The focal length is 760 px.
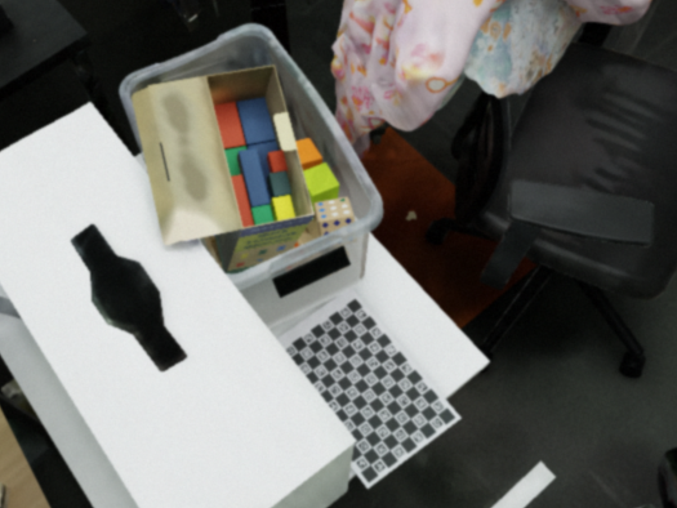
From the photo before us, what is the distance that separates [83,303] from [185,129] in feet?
0.849

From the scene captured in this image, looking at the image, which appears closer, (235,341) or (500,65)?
(235,341)

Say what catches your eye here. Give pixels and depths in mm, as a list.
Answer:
- large white box [185,462]: 842 mm
- black office chair [609,172]: 1597 mm
- toy brick box [185,103]: 988 mm

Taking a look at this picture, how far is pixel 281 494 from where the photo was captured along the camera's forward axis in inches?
32.75

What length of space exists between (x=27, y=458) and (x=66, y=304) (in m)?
1.132

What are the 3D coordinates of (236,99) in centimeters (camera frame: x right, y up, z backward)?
(-15.0, 22.6, -110.2)

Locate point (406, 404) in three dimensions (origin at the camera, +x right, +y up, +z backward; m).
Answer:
(0.112, -0.247, -1.266)

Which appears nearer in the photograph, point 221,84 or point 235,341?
point 235,341

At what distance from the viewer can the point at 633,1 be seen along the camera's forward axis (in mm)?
1230

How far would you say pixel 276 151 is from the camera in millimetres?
1067

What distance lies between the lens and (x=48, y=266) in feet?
3.089

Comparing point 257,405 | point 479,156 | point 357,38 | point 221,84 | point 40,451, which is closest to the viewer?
point 257,405

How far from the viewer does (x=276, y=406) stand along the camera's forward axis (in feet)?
2.874

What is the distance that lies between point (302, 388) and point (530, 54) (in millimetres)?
691

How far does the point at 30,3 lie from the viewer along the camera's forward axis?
158.4 cm

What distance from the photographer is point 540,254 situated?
60.21 inches

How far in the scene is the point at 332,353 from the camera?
1.305 metres

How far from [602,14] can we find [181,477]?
3.343 ft
